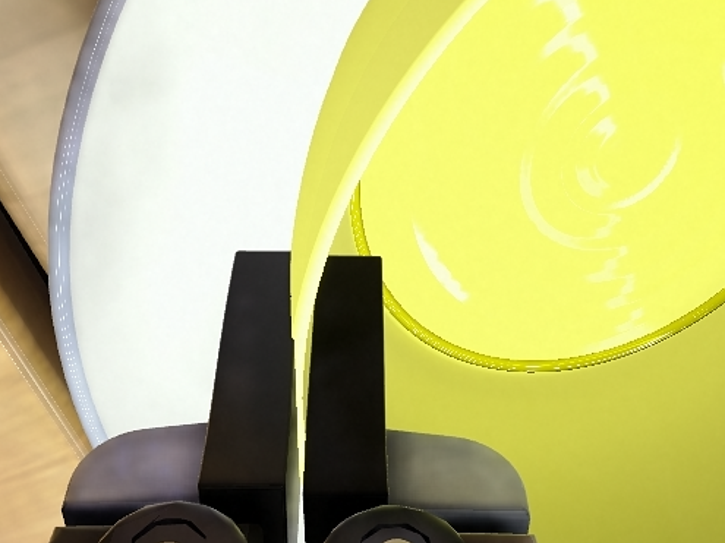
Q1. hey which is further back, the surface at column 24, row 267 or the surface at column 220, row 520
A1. the surface at column 24, row 267

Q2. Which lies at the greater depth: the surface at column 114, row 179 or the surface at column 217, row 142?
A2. the surface at column 217, row 142

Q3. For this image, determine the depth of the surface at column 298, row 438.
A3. 4.1 in

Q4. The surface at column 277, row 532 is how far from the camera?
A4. 3.4 in

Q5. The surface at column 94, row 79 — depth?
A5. 4.1 in

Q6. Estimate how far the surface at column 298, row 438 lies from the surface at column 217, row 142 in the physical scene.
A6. 2.4 in

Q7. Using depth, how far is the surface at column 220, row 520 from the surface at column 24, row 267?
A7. 6.6 in

